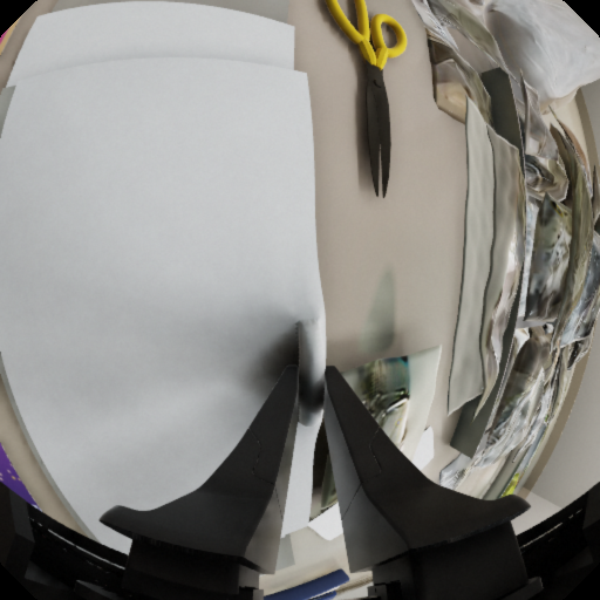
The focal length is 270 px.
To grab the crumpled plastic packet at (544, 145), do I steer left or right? Right
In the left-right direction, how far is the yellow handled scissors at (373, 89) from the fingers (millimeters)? 39 mm to the right
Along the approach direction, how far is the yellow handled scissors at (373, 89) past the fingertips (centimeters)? 9.1 cm
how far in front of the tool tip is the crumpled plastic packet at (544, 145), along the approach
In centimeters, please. 13.9 cm
